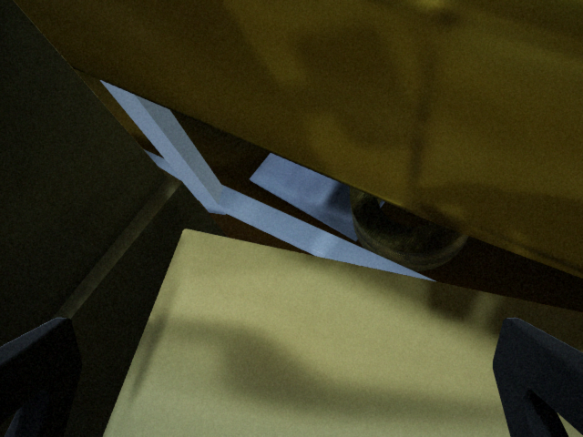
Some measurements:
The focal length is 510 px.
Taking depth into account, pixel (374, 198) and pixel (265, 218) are 12.4 centimeters apart.
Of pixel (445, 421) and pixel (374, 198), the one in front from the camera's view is pixel (445, 421).
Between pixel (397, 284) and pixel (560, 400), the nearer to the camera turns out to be pixel (560, 400).
